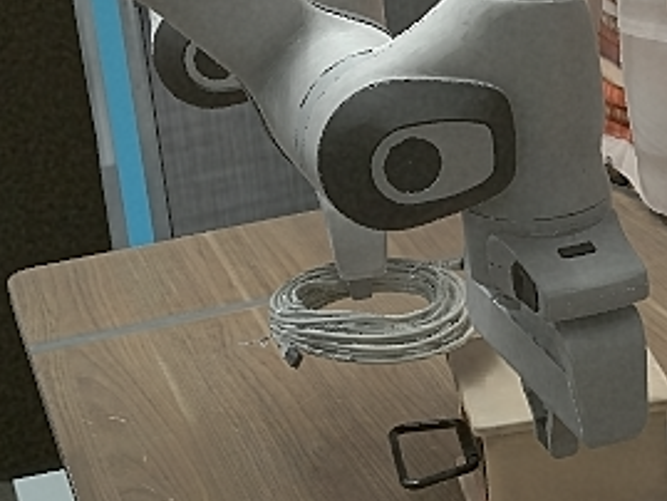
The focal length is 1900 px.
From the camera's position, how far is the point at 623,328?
41.69 inches

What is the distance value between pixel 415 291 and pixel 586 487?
0.212 meters

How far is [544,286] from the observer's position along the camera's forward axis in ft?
3.436

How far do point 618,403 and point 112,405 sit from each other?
29.55 inches

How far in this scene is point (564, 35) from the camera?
1045mm

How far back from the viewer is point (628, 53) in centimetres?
192.8

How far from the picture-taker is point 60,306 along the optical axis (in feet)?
6.384

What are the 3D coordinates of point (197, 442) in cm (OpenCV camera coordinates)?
(-11.6, 16.3, 163.5)

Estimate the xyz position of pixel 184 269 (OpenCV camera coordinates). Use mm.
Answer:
(-156, 19, 2001)

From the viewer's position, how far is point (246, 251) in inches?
79.79

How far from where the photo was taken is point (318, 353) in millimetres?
1423

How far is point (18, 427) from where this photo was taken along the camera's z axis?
342.3 centimetres

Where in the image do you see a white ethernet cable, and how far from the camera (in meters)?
(308, 293), 1.509 meters
